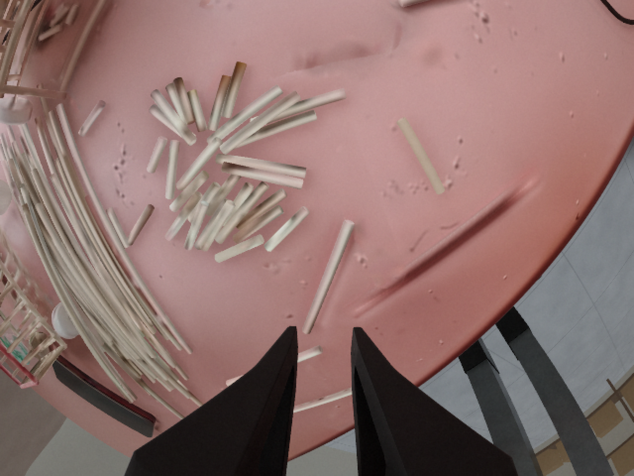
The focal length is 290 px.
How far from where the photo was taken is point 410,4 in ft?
0.301

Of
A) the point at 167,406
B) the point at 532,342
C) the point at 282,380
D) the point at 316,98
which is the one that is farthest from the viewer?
the point at 532,342

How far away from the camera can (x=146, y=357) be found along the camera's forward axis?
0.176m

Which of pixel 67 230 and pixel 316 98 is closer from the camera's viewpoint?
pixel 316 98

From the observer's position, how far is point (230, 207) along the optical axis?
13.0 cm

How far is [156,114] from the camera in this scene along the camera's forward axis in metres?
0.116

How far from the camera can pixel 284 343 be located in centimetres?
8.5

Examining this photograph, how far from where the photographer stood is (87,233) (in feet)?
0.477

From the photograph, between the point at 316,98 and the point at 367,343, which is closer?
the point at 367,343

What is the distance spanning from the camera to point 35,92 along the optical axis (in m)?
0.090

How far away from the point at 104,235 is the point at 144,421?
0.249 meters

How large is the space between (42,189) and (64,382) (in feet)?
0.957

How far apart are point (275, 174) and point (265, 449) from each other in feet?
0.364

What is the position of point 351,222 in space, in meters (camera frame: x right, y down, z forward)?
(0.017, -0.007, 0.138)

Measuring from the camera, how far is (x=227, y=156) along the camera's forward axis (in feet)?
0.410

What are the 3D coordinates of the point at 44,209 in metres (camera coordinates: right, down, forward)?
(-0.196, -0.020, 0.138)

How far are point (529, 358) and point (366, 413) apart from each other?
1.480ft
